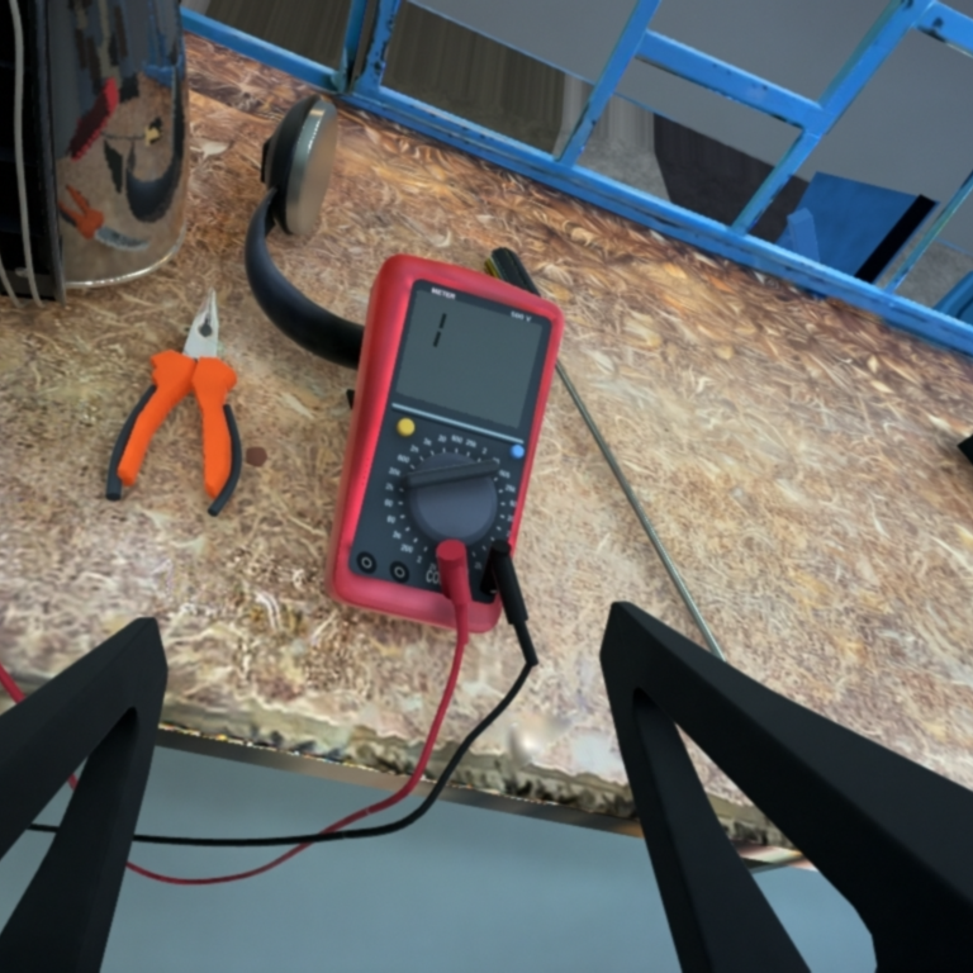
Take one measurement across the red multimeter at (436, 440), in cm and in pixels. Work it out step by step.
Real size ~ 16.9 cm
Opposite edges: (398, 617), (474, 269)
Size in pixels = sqrt((474 - 398)**2 + (617 - 269)**2) = 356 px
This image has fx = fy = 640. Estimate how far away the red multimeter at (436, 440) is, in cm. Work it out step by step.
Depth = focal length * real size / size in pixels = 640 * 16.9 / 356 = 30.4 cm
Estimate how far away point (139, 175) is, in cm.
33.0
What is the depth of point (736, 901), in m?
0.088
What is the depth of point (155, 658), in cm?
10.9
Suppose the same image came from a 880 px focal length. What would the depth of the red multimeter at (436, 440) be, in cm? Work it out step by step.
Depth = focal length * real size / size in pixels = 880 * 16.9 / 356 = 41.8 cm
